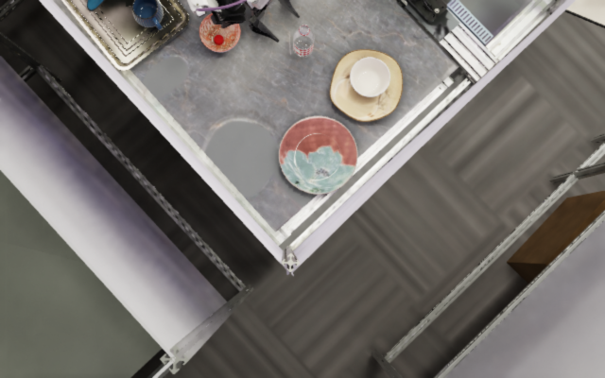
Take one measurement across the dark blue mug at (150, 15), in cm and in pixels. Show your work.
Actual size ≈ 8.4 cm
Edge pixels: (133, 15), (163, 15)
Size in pixels = 163 - 133 = 30 px
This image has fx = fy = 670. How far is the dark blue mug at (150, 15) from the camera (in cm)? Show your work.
Distance from the camera = focal length · actual size / size in pixels = 670 · 8.4 / 30 = 187.6 cm
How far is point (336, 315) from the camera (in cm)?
279.3
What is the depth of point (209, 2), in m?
1.633
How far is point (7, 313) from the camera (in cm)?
185.5
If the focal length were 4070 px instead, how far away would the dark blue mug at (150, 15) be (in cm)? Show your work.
Distance from the camera = focal length · actual size / size in pixels = 4070 · 8.4 / 30 = 1139.6 cm
